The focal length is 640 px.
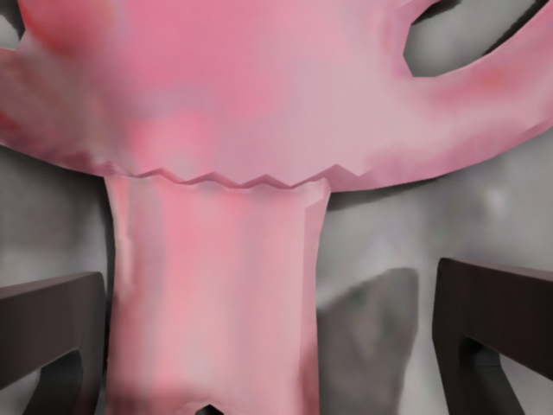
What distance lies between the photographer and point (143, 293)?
9.5 cm

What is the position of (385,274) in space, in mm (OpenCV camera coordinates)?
(20, 12, 115)

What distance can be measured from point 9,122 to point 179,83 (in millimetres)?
29

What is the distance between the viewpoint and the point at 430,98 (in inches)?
3.72

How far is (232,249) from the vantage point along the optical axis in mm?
93

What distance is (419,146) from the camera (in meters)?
0.093

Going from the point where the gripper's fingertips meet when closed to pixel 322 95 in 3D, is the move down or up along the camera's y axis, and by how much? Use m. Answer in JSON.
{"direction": "up", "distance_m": 0.032}

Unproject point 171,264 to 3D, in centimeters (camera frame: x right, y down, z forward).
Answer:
(-1.5, 0.8, 9.4)

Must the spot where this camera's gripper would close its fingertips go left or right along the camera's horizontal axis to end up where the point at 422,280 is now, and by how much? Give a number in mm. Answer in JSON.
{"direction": "right", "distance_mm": 27}

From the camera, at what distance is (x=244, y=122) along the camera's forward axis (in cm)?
9.1

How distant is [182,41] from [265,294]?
0.127 ft

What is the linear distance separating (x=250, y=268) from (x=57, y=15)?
48 millimetres

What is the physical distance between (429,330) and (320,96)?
1.93 inches

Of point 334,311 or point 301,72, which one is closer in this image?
point 301,72

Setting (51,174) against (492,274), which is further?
(51,174)

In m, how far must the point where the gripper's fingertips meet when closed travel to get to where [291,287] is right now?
0.014

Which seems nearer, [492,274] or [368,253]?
[492,274]

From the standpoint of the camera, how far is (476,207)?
0.352 ft

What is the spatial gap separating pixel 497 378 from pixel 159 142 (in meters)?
0.058

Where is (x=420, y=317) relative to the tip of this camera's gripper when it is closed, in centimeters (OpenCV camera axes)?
(2.7, 0.4, 1.0)

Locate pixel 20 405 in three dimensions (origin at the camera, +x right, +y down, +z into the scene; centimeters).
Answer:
(-4.1, 3.2, 10.3)

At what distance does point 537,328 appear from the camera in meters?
0.065

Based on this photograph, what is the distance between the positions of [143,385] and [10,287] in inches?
1.03

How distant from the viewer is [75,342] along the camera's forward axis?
0.292 ft

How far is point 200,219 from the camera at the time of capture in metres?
0.094
